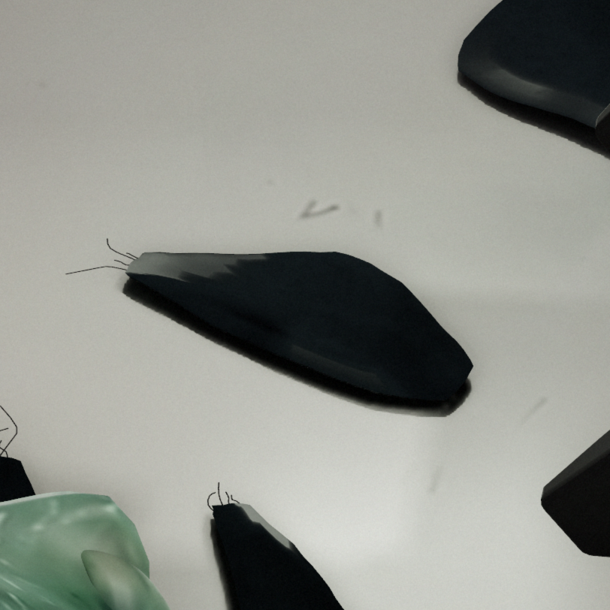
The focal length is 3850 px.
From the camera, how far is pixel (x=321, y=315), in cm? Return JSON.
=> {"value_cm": 70}
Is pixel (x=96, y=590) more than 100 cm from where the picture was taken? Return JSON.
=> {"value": false}
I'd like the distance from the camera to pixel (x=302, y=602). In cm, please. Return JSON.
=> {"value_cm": 65}
